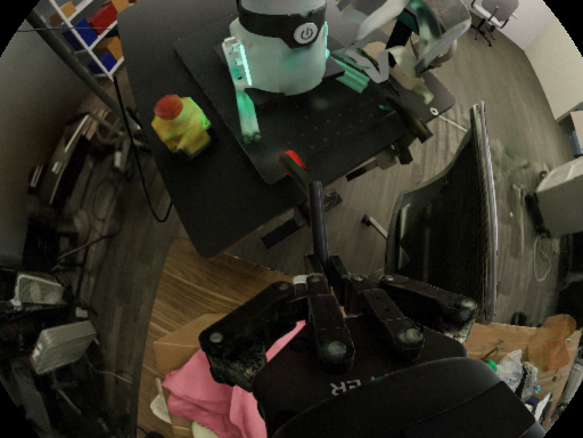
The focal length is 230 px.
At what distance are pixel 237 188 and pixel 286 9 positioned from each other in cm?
25.7

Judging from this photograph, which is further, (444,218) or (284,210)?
(444,218)

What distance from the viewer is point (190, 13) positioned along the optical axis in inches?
17.79

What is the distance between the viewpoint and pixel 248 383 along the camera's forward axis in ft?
0.219

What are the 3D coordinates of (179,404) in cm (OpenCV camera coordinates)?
(-17.0, 28.1, 23.9)

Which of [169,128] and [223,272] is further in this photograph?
[223,272]

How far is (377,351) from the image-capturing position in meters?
0.070

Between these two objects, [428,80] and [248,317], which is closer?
[248,317]

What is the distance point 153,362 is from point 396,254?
89.9 centimetres

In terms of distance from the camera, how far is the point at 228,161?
0.348 metres

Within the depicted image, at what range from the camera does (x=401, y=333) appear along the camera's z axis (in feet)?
0.222

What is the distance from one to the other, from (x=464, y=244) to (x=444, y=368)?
1.747ft

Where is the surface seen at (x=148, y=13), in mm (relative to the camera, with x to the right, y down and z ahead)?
(-521, -749, 475)

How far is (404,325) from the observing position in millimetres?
71

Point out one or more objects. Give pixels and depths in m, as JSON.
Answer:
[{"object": "chair", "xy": [446, 224], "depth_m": 0.569}, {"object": "stop button", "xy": [188, 119], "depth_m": 0.285}, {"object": "headset", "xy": [446, 18], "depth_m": 0.188}]

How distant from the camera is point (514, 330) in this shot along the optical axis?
1.715 feet

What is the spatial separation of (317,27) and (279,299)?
0.310 meters

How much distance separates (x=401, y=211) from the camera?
0.818m
